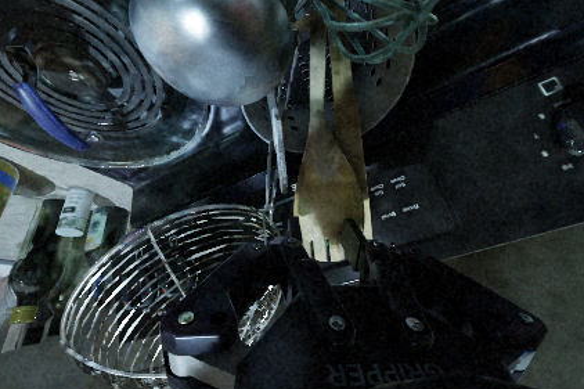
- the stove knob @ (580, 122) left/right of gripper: Right
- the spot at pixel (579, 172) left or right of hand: Right
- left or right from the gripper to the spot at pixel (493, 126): Right
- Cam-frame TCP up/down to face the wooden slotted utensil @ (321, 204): Up
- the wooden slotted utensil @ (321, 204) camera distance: 18.7 cm
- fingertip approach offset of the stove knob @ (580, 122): 3.0 cm
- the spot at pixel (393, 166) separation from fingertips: 13.1 cm
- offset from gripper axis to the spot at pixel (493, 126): Right: 18.0 cm, up: 7.2 cm
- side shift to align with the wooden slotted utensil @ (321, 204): Right: 0.4 cm
